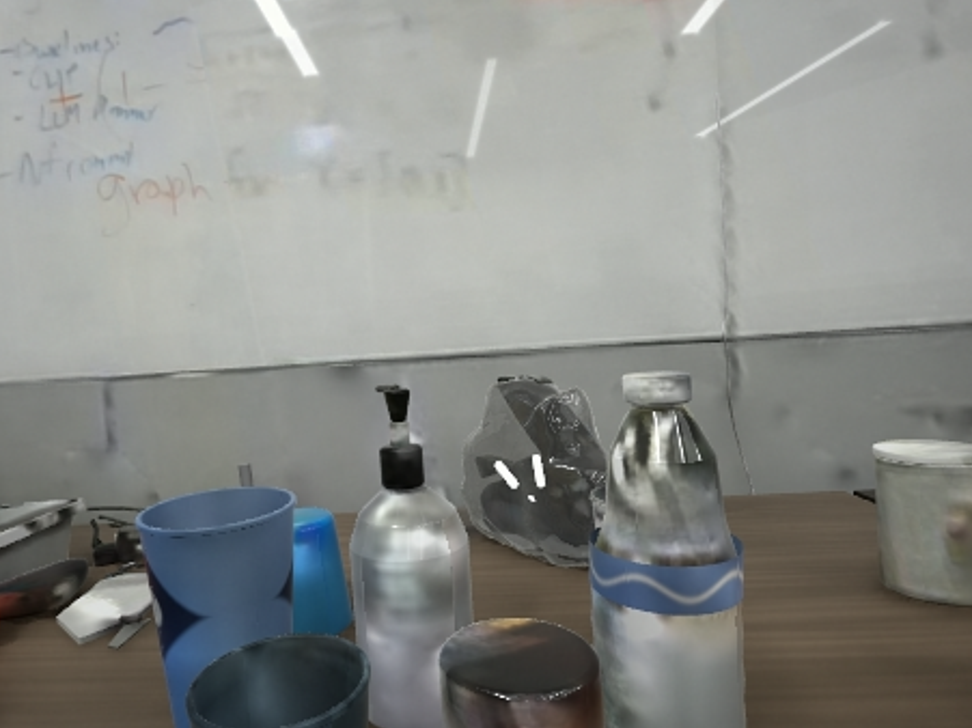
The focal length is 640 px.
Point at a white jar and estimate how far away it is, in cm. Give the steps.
Position in the image: (936, 498)
Edges: (932, 439), (935, 602)
Size in the image = √((935 − 932)² + (602 − 439)²) = 163 px
Actual size ≈ 12.2 cm
Distance = focal length × actual size ÷ size in the image = 640 × 12.2 ÷ 163 = 47.9 cm
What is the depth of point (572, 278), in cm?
80.3
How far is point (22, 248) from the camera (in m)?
0.859
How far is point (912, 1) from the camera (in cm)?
75.8
